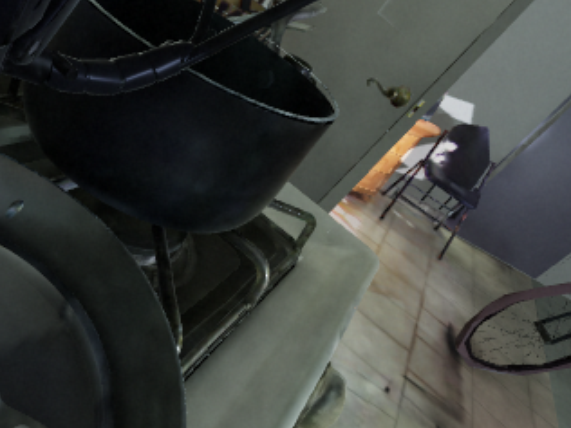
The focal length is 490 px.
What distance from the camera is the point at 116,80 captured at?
0.158 m

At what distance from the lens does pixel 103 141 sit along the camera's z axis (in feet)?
0.661

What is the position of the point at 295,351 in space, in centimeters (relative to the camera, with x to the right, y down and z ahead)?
(0.1, 7.9, 29.2)

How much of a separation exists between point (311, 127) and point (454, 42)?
131.1 cm

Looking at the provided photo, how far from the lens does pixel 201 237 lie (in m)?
0.370

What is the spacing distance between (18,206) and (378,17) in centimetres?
153.2

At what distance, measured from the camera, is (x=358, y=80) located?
1.585m

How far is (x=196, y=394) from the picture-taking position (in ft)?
0.754

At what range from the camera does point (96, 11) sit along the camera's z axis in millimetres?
186

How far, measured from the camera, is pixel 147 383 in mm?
175

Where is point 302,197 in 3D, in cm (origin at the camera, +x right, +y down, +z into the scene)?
(0.7, -1.6, 45.0)

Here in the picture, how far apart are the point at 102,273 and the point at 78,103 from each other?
7.6 centimetres

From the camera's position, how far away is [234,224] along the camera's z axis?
0.855 ft

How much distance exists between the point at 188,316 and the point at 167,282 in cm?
8.1

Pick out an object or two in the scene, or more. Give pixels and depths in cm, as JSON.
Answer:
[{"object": "grate", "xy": [235, 313], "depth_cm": 28.2}]
